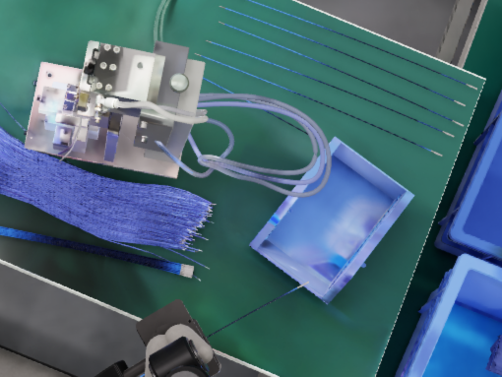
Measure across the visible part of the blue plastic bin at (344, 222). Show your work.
Physical span ≈ 18.5 cm
Edge pixels: (291, 276), (374, 165)
Span in the image = √((374 − 291)² + (276 − 165)²) = 139 px
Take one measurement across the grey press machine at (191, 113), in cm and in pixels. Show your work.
Physical span ≈ 28.9 cm
Edge pixels: (90, 98), (323, 133)
Span in the image = √((323 − 90)² + (133 − 98)²) = 236 px
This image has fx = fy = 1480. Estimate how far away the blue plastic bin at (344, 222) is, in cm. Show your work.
Distance = focal length × physical span / span in the image = 1480 × 18.5 / 139 = 197.0 cm
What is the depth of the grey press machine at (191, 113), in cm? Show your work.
Distance = focal length × physical span / span in the image = 1480 × 28.9 / 236 = 181.2 cm
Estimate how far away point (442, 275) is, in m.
2.305
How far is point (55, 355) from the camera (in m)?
2.789
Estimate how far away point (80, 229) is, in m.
2.005
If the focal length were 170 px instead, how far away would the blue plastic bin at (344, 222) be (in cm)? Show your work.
Distance = focal length × physical span / span in the image = 170 × 18.5 / 139 = 22.6 cm
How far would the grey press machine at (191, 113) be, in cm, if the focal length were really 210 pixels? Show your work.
Distance = focal length × physical span / span in the image = 210 × 28.9 / 236 = 25.7 cm
